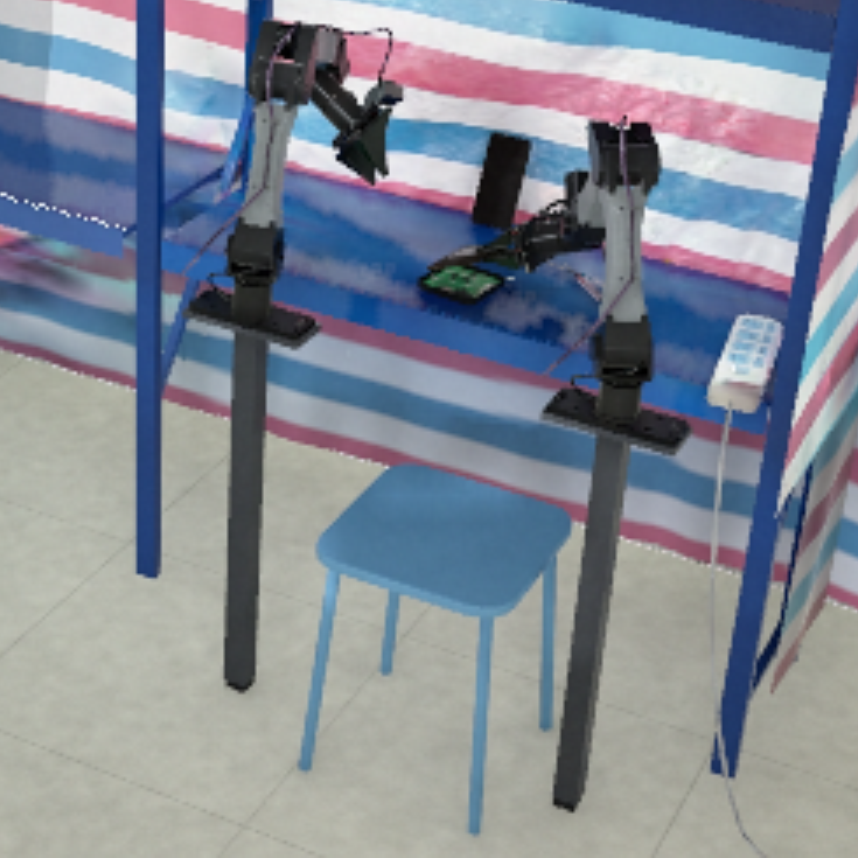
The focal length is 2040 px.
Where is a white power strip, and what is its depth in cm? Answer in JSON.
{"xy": [737, 386], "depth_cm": 310.3}
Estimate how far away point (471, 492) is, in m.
3.377
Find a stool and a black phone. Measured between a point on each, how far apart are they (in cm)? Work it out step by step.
Stool: at (446, 548), depth: about 322.5 cm
Black phone: at (506, 190), depth: about 362.9 cm
Gap across the image: about 61.1 cm
Depth gap = 362.9 - 322.5 = 40.4 cm
Straight-line distance = sqrt(gap across the image^2 + depth gap^2) = sqrt(61.1^2 + 40.4^2) = 73.2 cm
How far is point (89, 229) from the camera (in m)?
3.601
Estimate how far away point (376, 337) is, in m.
3.938
